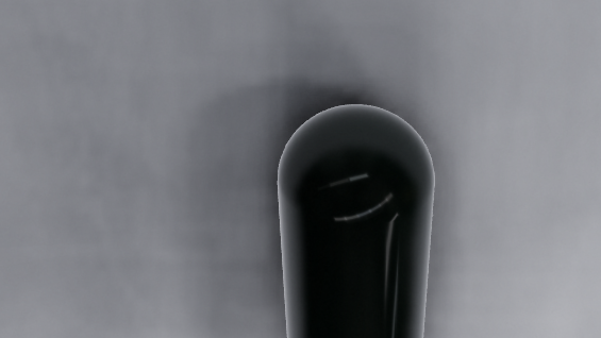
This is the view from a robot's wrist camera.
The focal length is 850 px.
- distance camera point 206,131
(Unit: inches)
- 4.0 inches
- How far off is point 142,310 from whoever took this picture, in inches?
- 4.7 inches
- Tell me how far it is between point 548,181 and point 185,72. (Unit: inches)
- 1.8 inches
- How much distance separates the camera from point 555,72, in inches?
- 3.7 inches
- Estimate how far from the lens point 185,72 is. (Unit: inches)
- 3.8 inches
